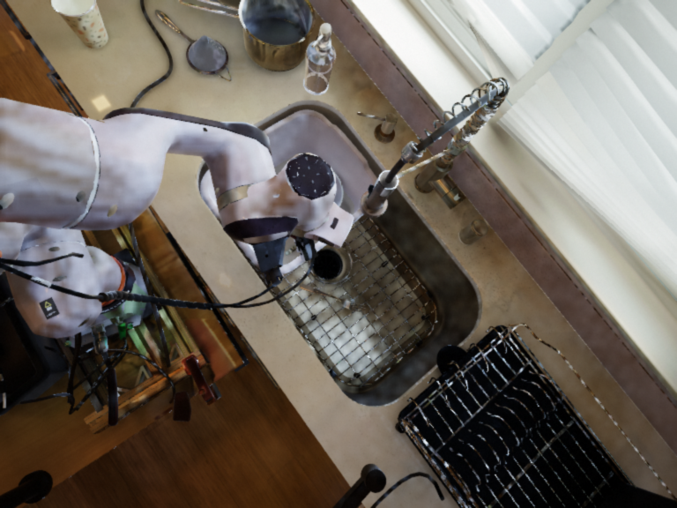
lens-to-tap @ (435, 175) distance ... 92.5 centimetres
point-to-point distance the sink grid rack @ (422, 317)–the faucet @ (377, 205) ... 53.6 centimetres
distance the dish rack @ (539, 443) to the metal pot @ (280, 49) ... 104.0 centimetres
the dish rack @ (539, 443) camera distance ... 88.1 centimetres
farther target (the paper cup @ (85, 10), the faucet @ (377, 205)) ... the paper cup
